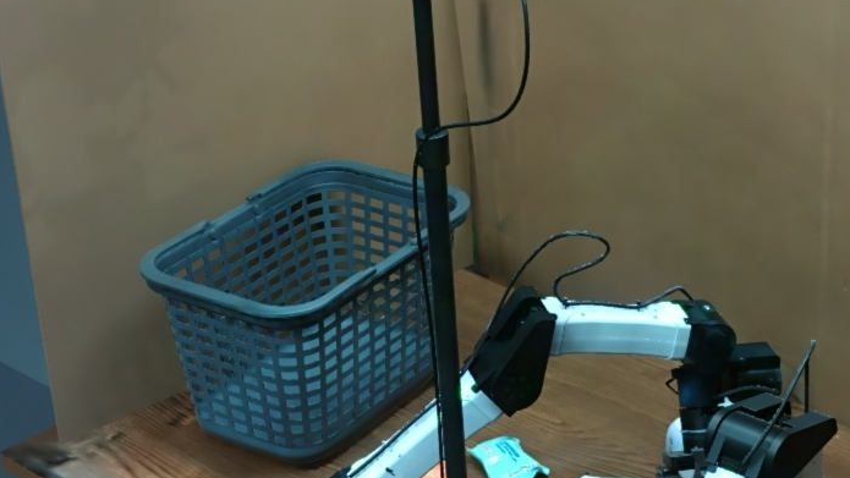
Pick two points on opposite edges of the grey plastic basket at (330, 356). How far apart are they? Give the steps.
True size ≈ 40.1 cm
Edges: (261, 187), (358, 436)
Size in pixels = √((358 − 261)² + (436 − 187)²) = 267 px
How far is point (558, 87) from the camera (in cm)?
297.3
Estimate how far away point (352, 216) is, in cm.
300.3
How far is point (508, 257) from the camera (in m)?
3.21
